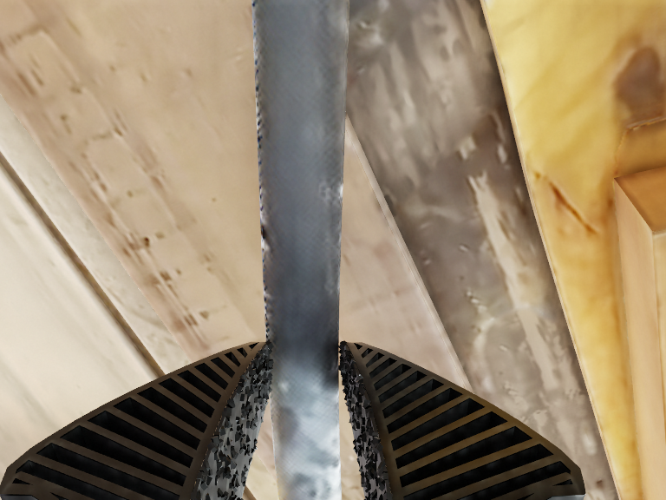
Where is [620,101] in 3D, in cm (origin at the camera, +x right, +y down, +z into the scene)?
(7.7, -4.0, 17.6)

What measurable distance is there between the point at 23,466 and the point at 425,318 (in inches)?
5.62

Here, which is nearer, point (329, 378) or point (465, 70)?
point (329, 378)

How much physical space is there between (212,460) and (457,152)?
0.446ft

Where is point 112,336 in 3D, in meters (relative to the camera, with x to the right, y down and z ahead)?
(-0.080, 0.031, 0.240)

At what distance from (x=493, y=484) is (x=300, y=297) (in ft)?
0.158

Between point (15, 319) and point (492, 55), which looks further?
point (15, 319)

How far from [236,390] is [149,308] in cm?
13.8

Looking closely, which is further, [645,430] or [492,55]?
[645,430]

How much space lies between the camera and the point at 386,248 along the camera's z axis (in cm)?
20.0

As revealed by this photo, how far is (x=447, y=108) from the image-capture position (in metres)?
0.195

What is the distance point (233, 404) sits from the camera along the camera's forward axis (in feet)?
0.329

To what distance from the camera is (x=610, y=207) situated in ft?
0.629

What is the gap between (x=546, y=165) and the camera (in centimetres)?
18.7

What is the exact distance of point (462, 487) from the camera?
89 millimetres

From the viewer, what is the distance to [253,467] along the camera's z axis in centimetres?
27.1

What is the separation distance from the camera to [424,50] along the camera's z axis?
18.7cm
